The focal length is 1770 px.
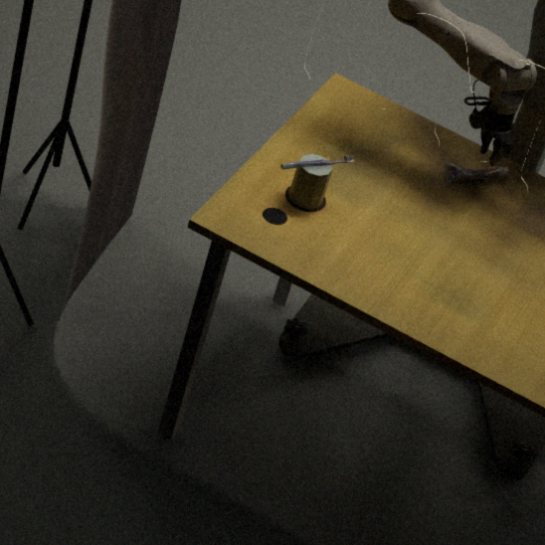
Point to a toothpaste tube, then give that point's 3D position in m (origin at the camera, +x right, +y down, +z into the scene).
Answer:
[454, 175], at (0.455, -0.243, 4.437)

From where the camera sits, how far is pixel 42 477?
14.402 ft

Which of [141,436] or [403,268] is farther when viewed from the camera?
[141,436]

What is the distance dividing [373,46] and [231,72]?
0.60 metres

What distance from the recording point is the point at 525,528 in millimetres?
4647

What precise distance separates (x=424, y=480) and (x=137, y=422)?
774 millimetres

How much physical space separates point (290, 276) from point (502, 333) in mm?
502

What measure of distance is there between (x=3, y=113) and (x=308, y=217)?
1.57m

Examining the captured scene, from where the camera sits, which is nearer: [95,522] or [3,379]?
[95,522]

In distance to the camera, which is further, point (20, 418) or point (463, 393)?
point (463, 393)

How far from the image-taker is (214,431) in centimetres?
464.5

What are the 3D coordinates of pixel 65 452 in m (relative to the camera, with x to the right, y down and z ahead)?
(-0.524, 0.453, 4.470)

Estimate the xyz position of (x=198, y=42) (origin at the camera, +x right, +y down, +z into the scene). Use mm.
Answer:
(-250, -776, 5963)

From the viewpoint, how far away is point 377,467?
15.369 feet

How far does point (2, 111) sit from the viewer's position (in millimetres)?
5435

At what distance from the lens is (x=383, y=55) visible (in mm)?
6170

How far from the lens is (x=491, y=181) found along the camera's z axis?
14.703 feet

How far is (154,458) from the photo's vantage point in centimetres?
452.3
